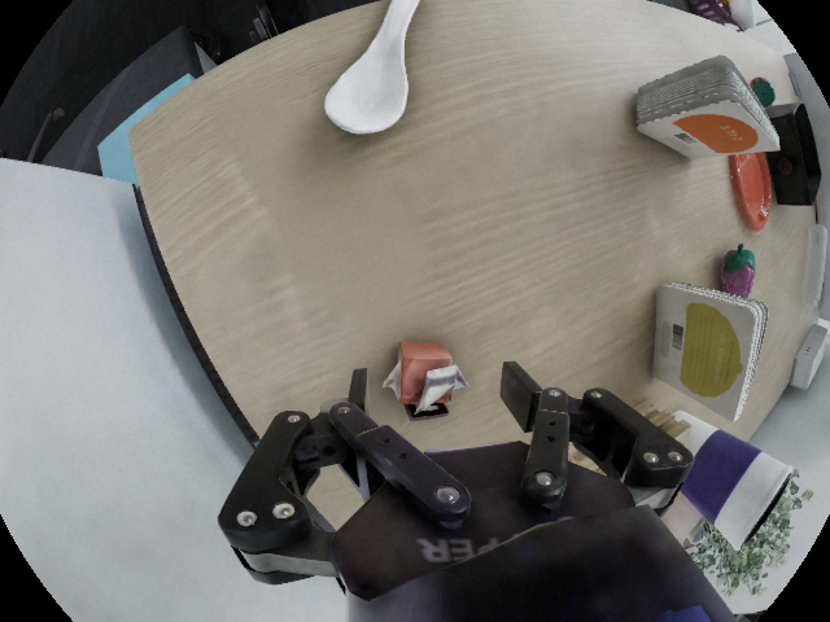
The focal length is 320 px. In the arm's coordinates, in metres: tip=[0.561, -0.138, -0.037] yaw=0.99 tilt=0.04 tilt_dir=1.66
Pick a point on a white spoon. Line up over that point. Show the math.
White spoon: pixel (368, 108)
Spot straight below the gripper: (432, 371)
Offset right in the image ≈ -0.032 m
Offset up in the image ≈ 0.152 m
Image right, in the arm's axes = (cos(yaw), sin(yaw)) = (cos(0.99), sin(0.99)) = (0.549, 0.836)
Image up, in the arm's axes = (-sin(yaw), cos(yaw)) = (-0.836, 0.549)
Move = offset right × image right + offset up × image up = -0.032 × (0.549, 0.836) + 0.152 × (-0.836, 0.549) = (-0.145, 0.057) m
Target = tip + move = (0.561, -0.138) + (-0.145, 0.057) = (0.416, -0.081) m
Distance to move = √((-0.145)² + 0.057²) = 0.156 m
Lined up to begin with (within 0.02 m)? 0.156 ≥ 0.02, so no
